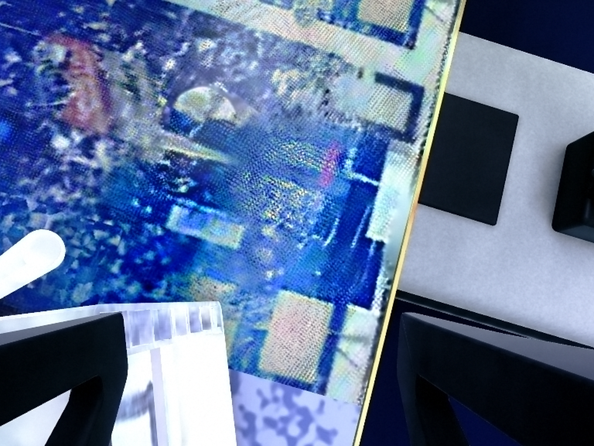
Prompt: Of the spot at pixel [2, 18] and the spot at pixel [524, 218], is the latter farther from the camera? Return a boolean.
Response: True

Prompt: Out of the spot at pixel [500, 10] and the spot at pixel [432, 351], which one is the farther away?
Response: When the spot at pixel [500, 10] and the spot at pixel [432, 351] are compared by camera distance, the farther is the spot at pixel [500, 10].

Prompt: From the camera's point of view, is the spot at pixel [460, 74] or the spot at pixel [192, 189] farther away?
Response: In this photo, of the spot at pixel [192, 189] and the spot at pixel [460, 74], the more distant one is the spot at pixel [460, 74].

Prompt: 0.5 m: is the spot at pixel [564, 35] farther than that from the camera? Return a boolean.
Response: True

